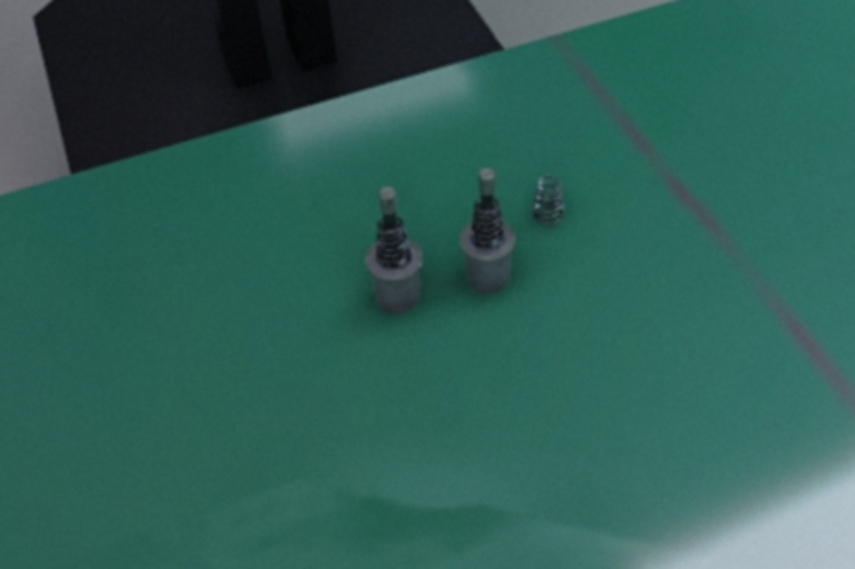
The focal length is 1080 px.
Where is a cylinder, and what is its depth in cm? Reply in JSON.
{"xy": [482, 269], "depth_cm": 58.4}
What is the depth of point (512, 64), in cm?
74.5
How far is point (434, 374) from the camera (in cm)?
56.2
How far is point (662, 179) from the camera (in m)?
0.669
